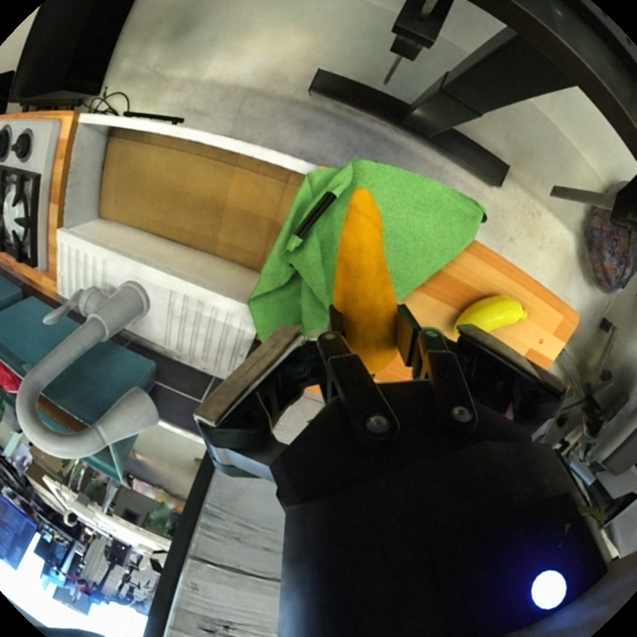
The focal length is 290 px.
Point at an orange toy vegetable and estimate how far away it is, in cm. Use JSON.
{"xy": [376, 298], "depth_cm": 14.8}
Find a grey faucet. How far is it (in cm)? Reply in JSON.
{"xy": [91, 441], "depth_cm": 15.1}
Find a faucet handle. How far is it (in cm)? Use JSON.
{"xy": [79, 296], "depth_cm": 25.4}
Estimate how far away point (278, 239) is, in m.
0.260
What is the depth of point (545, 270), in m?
0.814
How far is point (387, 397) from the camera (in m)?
0.093
